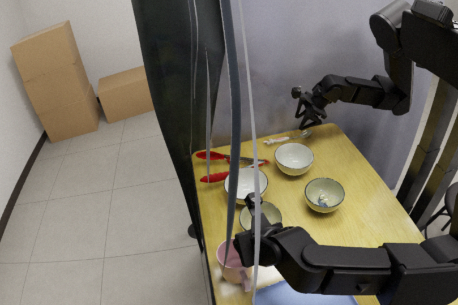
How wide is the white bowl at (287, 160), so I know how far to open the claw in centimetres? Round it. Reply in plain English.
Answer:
A gripper closing on the white bowl at (287, 160) needs an opening of about 12 centimeters.
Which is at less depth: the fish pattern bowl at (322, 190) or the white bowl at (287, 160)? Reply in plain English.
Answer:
Comparing the fish pattern bowl at (322, 190) and the white bowl at (287, 160), the smaller distance from the camera belongs to the fish pattern bowl.
